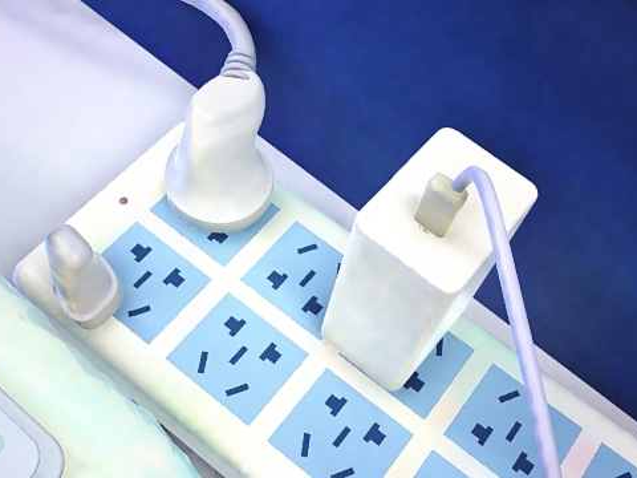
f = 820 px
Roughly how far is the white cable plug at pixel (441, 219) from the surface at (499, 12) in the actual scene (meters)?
~0.061 meters
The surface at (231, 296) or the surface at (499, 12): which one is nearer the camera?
the surface at (499, 12)
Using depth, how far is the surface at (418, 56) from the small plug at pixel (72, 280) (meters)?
~0.122 meters
